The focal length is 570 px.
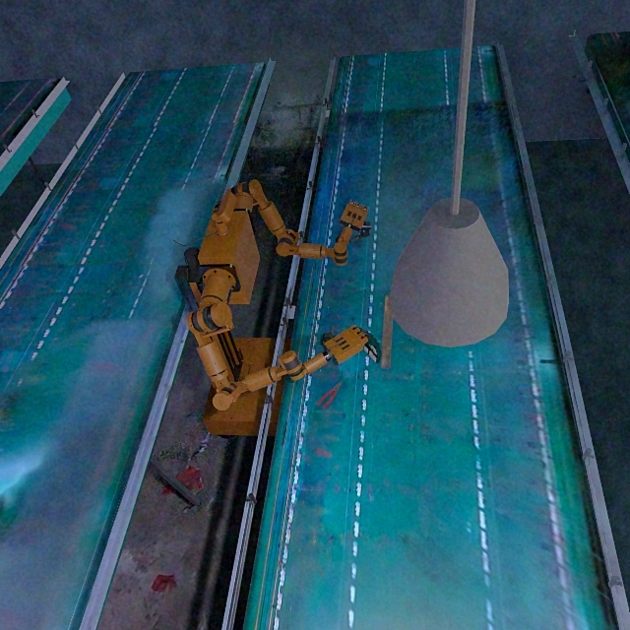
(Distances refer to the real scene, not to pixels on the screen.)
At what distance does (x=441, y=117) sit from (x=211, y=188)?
5.244 feet

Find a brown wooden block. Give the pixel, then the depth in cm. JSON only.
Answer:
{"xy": [387, 361], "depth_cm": 254.7}

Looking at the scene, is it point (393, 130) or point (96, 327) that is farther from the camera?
point (393, 130)

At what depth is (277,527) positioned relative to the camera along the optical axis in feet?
7.039

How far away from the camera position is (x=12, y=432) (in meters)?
2.578

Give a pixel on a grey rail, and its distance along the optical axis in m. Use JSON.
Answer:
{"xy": [244, 525], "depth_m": 2.187}

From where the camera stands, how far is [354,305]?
282.2cm

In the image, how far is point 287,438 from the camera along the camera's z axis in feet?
7.824

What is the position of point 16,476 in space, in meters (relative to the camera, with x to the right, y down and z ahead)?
(-1.265, 0.685, 2.426)

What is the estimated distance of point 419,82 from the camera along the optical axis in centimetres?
416.1

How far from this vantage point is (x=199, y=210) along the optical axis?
3487mm

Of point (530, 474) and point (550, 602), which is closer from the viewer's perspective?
point (550, 602)

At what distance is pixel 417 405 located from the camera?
2.412 metres

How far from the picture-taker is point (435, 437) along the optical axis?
2.304 metres

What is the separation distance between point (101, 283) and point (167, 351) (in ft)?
2.203

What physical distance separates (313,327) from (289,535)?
99.5cm

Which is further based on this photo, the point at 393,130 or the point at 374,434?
the point at 393,130

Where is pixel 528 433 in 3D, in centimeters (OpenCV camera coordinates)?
(84.2, 46.9, 226.5)

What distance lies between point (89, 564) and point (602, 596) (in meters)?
1.802
